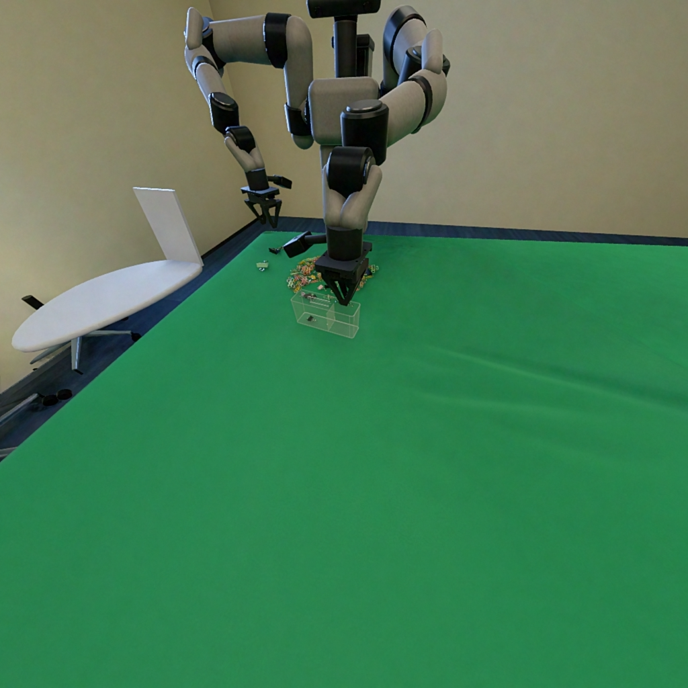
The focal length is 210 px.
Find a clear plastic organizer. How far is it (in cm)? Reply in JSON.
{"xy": [309, 304], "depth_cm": 50.7}
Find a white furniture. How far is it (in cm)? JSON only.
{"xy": [74, 326], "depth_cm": 97.0}
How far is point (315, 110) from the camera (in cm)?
61.9
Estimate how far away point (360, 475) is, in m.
0.299
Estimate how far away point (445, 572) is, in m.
0.236
